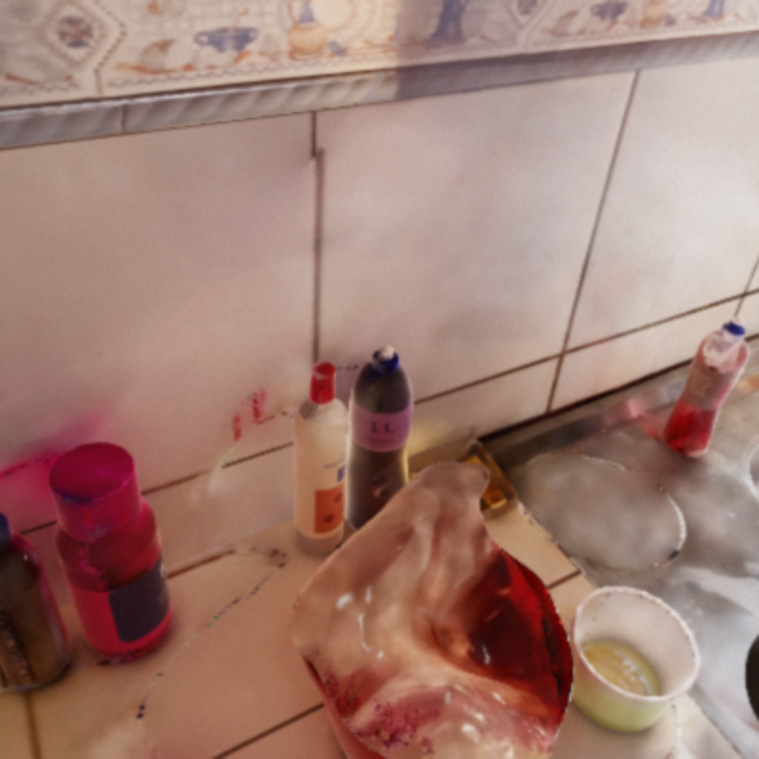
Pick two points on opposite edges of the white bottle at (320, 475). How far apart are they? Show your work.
Physical span: about 5.6 cm
Opposite edges: (294, 475), (346, 475)
Span in the image = 346 - 294 = 52 px
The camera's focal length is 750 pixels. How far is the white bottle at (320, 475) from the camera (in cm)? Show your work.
Depth = focal length * physical span / span in the image = 750 * 5.6 / 52 = 80.8 cm
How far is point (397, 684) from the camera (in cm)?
60.8
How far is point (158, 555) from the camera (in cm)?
70.7
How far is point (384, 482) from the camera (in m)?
0.839
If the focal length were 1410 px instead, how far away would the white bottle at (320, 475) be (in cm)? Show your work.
Depth = focal length * physical span / span in the image = 1410 * 5.6 / 52 = 151.8 cm
